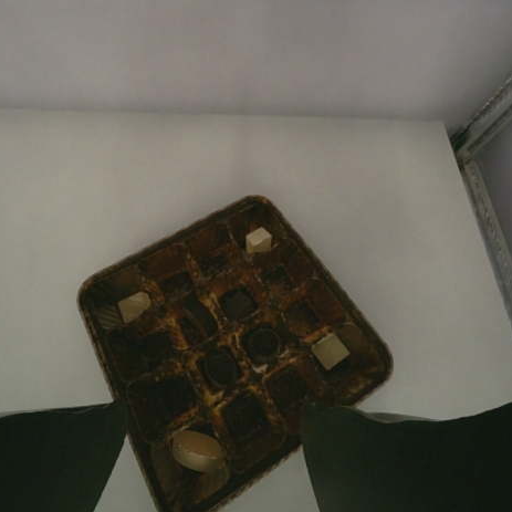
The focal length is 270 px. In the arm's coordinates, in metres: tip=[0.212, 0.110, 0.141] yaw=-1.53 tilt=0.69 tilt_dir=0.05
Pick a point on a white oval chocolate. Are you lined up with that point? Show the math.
White oval chocolate: at (190, 442)
Where the gripper would land if lowered vertically: (228, 382)
Offset right in the picture ≈ -0.029 m
Offset up in the picture ≈ -0.042 m
Picture right, in the arm's axes = (cos(yaw), sin(yaw)) = (cos(-1.53), sin(-1.53)) = (0.041, -0.999)
Picture up, in the arm's axes = (-sin(yaw), cos(yaw)) = (0.999, 0.041)
Move = offset right × picture right + offset up × picture up = -0.029 × (0.041, -0.999) + (-0.042) × (0.999, 0.041) = (-0.043, 0.027) m
New position = tip + move = (0.212, 0.110) + (-0.043, 0.027) = (0.169, 0.137) m
Distance to move = √((-0.043)² + 0.027²) = 0.051 m
Lined up (within 0.02 m)? 0.051 ≥ 0.02, so no
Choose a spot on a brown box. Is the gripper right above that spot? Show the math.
Brown box: at (87, 326)
Where the gripper would land if lowered vertically: (228, 382)
Offset right in the picture ≈ -0.103 m
Offset up in the picture ≈ 0.039 m
Picture right, in the arm's axes = (cos(yaw), sin(yaw)) = (cos(-1.53), sin(-1.53)) = (0.041, -0.999)
Picture up, in the arm's axes = (-sin(yaw), cos(yaw)) = (0.999, 0.041)
Move = offset right × picture right + offset up × picture up = -0.103 × (0.041, -0.999) + 0.039 × (0.999, 0.041) = (0.035, 0.104) m
New position = tip + move = (0.212, 0.110) + (0.035, 0.104) = (0.247, 0.214) m
Distance to move = √(0.035² + 0.104²) = 0.110 m
Lined up (within 0.02 m)? 0.110 ≥ 0.02, so no
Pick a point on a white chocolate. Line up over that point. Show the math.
White chocolate: at (332, 352)
Where the gripper would land if lowered vertically: (228, 382)
Offset right in the picture ≈ 0.088 m
Offset up in the picture ≈ 0.024 m
Picture right, in the arm's axes = (cos(yaw), sin(yaw)) = (cos(-1.53), sin(-1.53)) = (0.041, -0.999)
Picture up, in the arm's axes = (-sin(yaw), cos(yaw)) = (0.999, 0.041)
Move = offset right × picture right + offset up × picture up = 0.088 × (0.041, -0.999) + 0.024 × (0.999, 0.041) = (0.028, -0.087) m
New position = tip + move = (0.212, 0.110) + (0.028, -0.087) = (0.240, 0.023) m
Distance to move = √(0.028² + (-0.087)²) = 0.091 m
Already lined up (within 0.02 m)? 0.091 ≥ 0.02, so no
